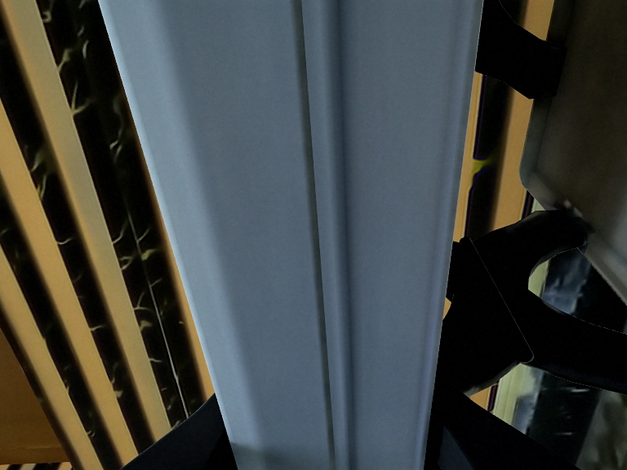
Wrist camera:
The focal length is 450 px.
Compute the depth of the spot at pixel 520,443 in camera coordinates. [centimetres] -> Roughly 6.4 cm.
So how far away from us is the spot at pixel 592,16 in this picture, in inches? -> About 9.5 in from the camera.
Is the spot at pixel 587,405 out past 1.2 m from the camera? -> no
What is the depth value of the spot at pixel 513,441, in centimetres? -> Close to 6.4 cm.
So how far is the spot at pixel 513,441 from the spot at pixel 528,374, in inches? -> Around 21.5 in, point to point.
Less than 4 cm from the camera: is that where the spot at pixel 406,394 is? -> no
